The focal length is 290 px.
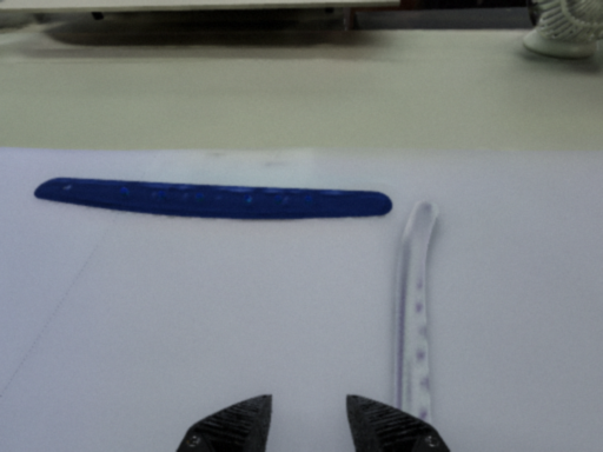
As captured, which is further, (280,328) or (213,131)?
(213,131)

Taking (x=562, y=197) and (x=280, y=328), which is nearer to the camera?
(x=280, y=328)

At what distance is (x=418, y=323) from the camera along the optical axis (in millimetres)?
217

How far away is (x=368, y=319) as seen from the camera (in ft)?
0.735

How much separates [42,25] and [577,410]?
119.2 centimetres

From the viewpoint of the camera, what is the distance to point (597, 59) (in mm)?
523

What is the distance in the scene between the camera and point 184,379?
20.0cm

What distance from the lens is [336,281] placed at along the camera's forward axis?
9.67 inches

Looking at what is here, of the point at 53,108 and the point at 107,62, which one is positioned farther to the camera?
the point at 107,62

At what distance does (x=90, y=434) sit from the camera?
181 mm

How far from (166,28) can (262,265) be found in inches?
29.16

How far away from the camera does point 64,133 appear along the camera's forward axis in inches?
16.03

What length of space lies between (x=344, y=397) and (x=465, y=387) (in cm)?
8.0

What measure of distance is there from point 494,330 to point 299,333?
0.144m

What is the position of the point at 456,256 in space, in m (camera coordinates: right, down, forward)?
(0.137, 0.027, 0.259)

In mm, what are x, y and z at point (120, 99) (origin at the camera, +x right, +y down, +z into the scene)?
(-290, -203, 469)

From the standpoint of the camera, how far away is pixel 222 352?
0.211 metres
